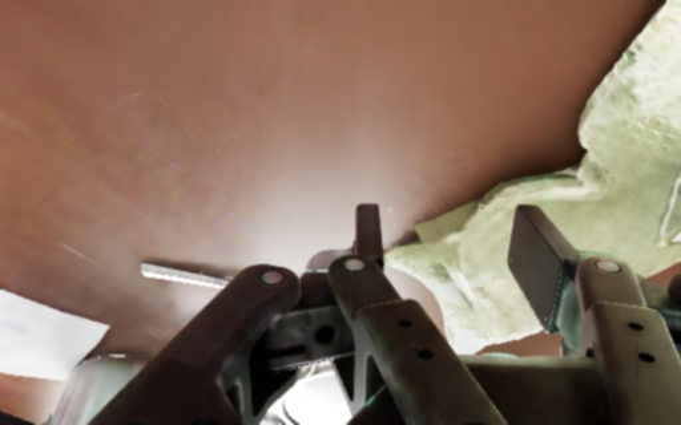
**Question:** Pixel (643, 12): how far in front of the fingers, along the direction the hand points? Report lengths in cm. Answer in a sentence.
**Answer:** Along where the gripper points, the separation between its tips and pixel (643, 12) is 11.5 cm.

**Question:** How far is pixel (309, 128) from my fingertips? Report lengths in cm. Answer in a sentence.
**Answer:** The gap between the jaw tips and pixel (309, 128) is about 15.7 cm.

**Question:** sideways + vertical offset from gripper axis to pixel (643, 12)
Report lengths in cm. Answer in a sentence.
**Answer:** Aligning the claw with pixel (643, 12) in the tool frame takes 10.7 cm right and 5.5 cm up.

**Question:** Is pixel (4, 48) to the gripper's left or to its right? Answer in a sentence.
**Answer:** Horizontally, pixel (4, 48) is offset from the gripper to the left.

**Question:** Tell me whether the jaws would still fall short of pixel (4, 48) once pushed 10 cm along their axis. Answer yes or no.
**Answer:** yes

